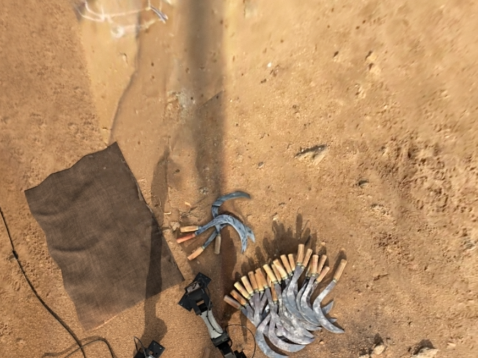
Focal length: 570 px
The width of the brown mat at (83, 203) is 63 cm.
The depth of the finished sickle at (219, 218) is 317 cm.
